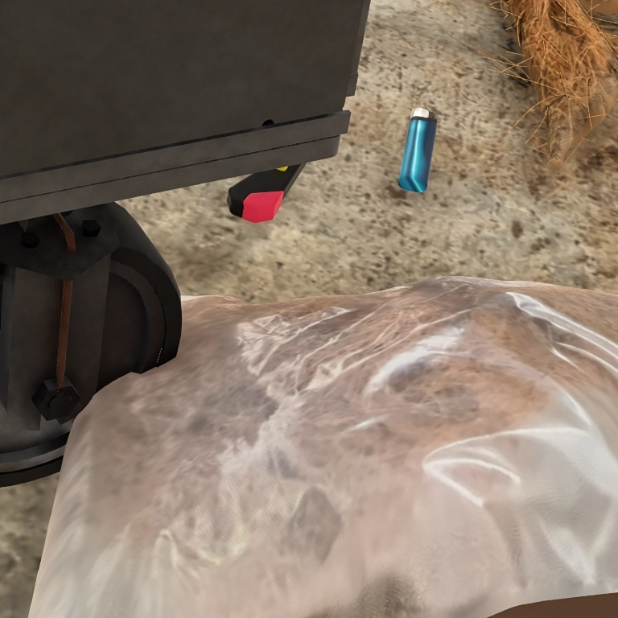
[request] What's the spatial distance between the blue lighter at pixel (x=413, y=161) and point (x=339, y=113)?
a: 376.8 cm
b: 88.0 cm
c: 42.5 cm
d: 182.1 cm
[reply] c
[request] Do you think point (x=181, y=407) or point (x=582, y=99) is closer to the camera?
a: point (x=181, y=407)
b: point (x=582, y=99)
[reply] a
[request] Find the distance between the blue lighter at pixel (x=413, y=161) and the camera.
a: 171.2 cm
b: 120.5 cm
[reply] b
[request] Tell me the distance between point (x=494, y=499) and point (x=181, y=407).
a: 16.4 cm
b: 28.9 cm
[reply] a
